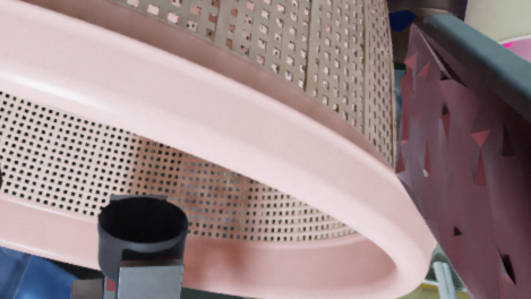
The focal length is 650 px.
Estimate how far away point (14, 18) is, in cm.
15.8
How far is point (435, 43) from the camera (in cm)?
7.3
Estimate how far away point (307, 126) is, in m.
0.187
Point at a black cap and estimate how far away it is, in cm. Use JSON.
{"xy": [154, 229], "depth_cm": 25.8}
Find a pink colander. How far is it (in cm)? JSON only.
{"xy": [177, 84], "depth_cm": 16.7}
